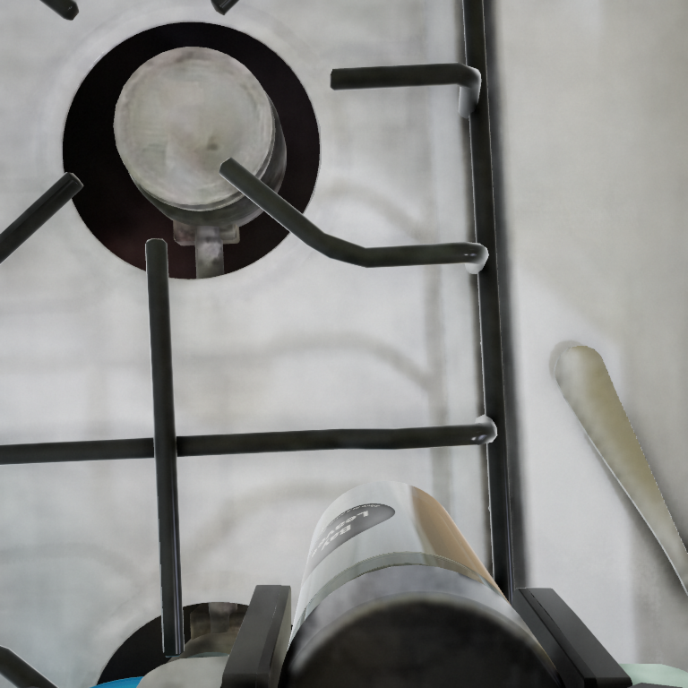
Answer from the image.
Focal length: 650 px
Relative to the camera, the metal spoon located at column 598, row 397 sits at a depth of 0.228 m.
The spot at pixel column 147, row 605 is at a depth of 0.252 m.
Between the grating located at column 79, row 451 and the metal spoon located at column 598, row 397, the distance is 0.177 m.
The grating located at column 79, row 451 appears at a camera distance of 0.210 m.
